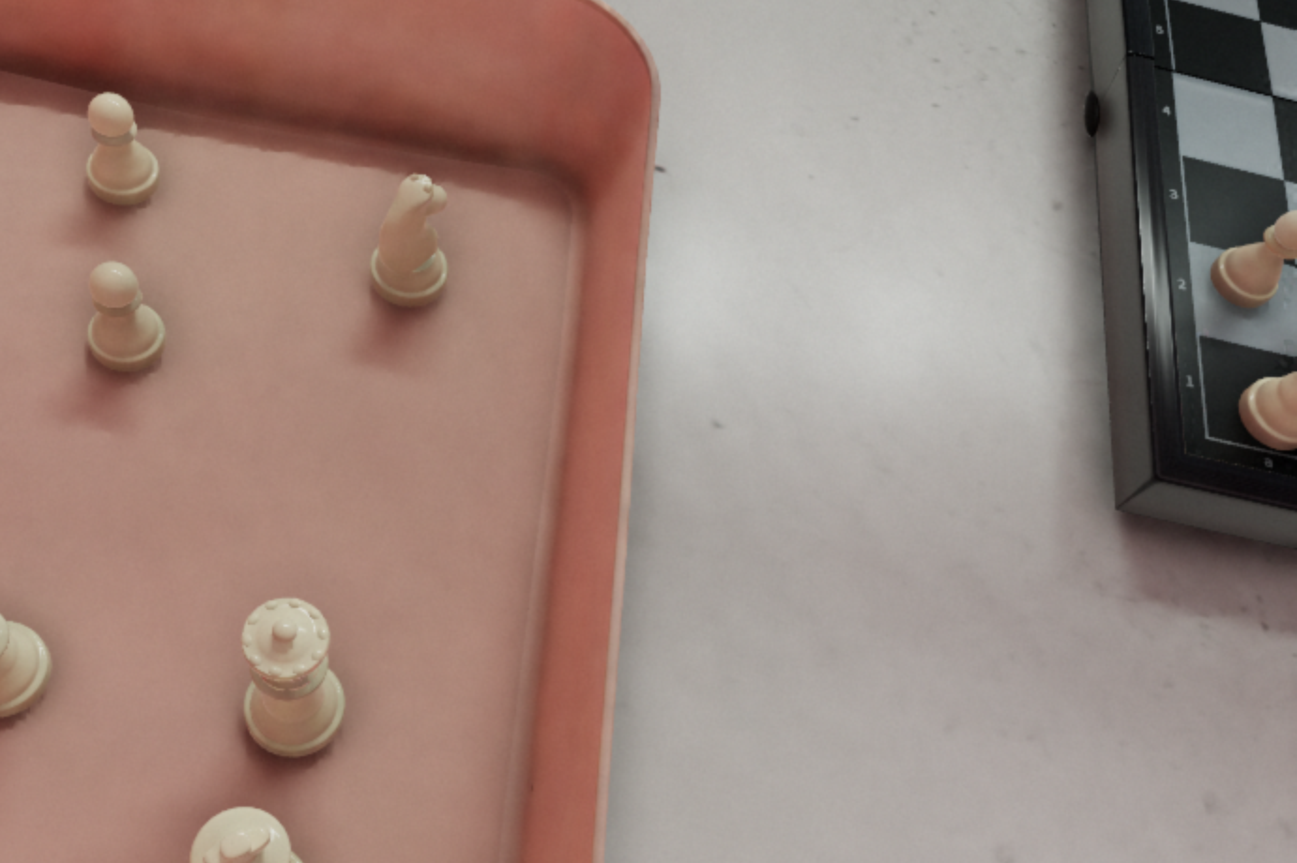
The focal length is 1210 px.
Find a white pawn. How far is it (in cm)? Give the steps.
Position in the image: (117, 301)
Opposite edges: (94, 316), (159, 316)
Apparent span = 159 - 94 = 65 px
Physical span ~ 1.3 cm
Distance = focal length * physical span / apparent span = 1210 * 1.3 / 65 = 24.2 cm
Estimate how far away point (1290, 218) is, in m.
0.266
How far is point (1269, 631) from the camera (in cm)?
27.1
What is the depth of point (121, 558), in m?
0.231
